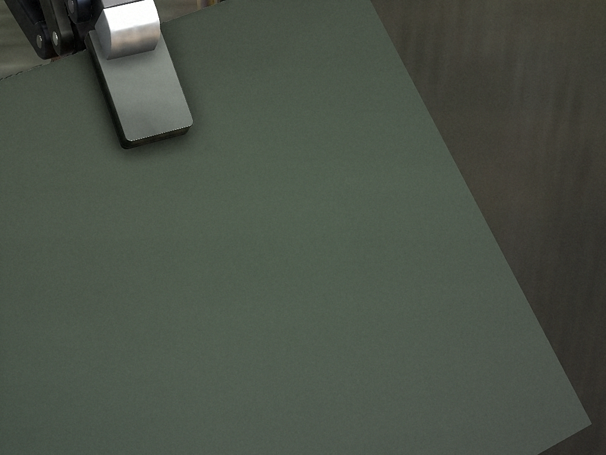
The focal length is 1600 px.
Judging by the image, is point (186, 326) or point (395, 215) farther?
point (395, 215)

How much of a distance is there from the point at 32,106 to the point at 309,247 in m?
0.093

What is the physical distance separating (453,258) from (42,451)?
14.5 cm

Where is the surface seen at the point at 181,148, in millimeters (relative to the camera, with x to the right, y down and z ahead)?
(-36, -24, 480)

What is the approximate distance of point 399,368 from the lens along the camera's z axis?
0.485m

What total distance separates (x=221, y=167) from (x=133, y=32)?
4.9 cm

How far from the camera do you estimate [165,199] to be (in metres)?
0.473

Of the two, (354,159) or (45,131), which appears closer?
(45,131)

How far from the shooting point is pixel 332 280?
48.5 centimetres

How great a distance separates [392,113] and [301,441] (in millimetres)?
112

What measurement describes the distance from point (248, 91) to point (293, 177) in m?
0.030

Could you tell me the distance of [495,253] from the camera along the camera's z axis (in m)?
0.509

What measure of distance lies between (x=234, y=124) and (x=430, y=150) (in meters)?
0.066

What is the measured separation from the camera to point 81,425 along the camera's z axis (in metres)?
0.444

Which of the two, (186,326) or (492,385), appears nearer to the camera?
(186,326)

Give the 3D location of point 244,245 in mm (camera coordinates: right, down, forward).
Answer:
(-17, 5, 478)

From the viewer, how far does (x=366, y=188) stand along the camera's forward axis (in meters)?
0.499

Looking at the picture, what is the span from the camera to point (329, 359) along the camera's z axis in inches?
18.79

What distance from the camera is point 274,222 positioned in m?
0.484

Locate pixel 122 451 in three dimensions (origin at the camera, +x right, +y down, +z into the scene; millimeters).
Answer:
(-51, 63, 446)

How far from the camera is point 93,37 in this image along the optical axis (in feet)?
1.553
